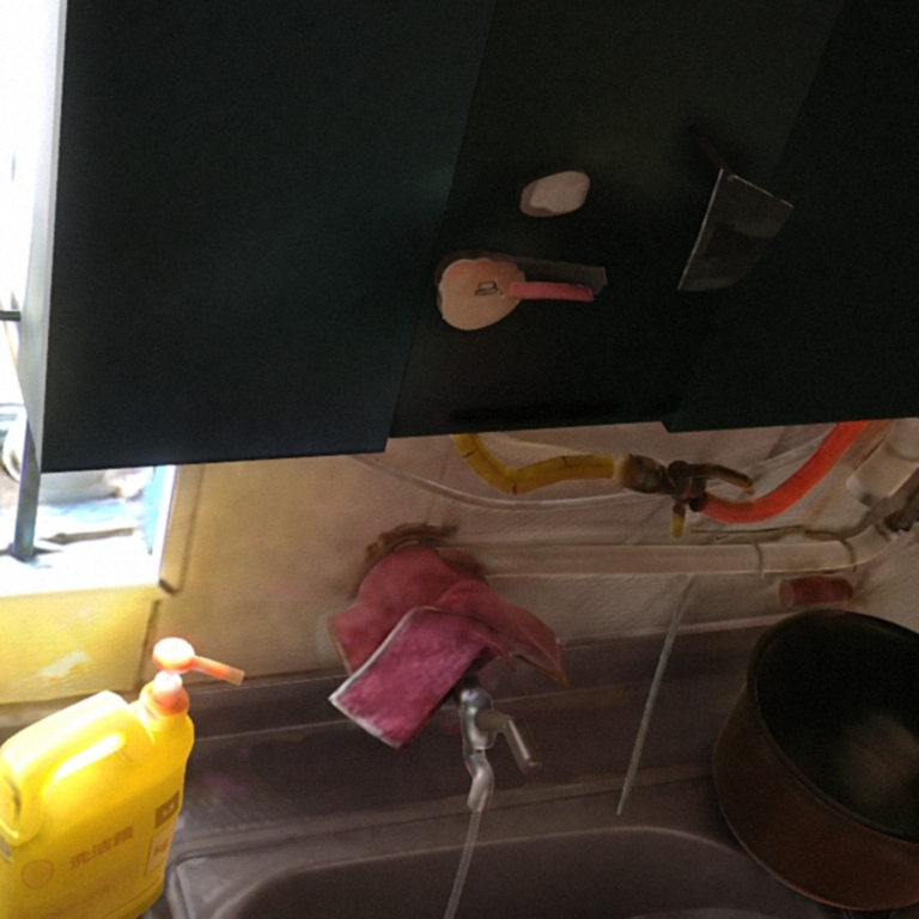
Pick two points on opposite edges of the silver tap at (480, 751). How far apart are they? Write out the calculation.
Actual size: about 9.1 cm
Endpoints: (469, 677), (488, 806)
Apparent size = sqrt((488 - 469)^2 + (806 - 677)^2) = 130 px
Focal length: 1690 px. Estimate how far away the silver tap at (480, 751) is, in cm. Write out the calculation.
Depth = focal length * actual size / apparent size = 1690 * 9.1 / 130 = 118.3 cm
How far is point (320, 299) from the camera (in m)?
0.837
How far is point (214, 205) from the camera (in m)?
0.777
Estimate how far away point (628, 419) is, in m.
0.971
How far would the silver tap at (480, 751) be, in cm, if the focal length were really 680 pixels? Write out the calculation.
Depth = focal length * actual size / apparent size = 680 * 9.1 / 130 = 47.6 cm
